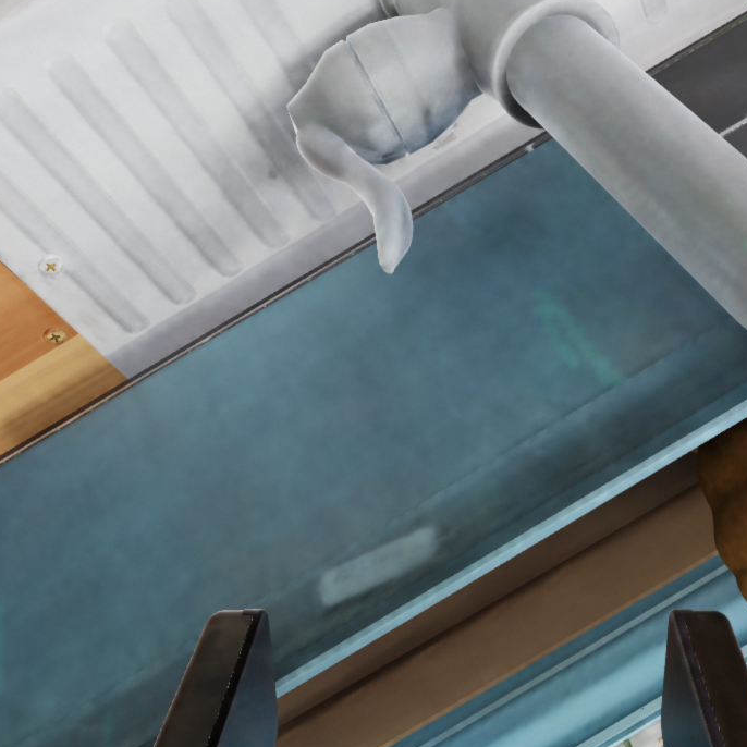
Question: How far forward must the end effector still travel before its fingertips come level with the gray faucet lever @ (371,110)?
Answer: Still 0.123 metres.

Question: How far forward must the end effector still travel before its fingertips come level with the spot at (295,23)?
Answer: Still 0.175 metres.

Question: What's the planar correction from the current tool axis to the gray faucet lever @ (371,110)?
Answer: To center the gray faucet lever @ (371,110) on the tool axis, the gripper moves 0.025 metres to the left and 0.056 metres up.

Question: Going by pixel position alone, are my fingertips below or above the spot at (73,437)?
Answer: In the photo, the fingertips are below the spot at (73,437).

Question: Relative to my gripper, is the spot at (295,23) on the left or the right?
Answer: My answer: left.

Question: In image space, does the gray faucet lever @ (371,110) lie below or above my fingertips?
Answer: The gray faucet lever @ (371,110) appears above the fingertips in the image.

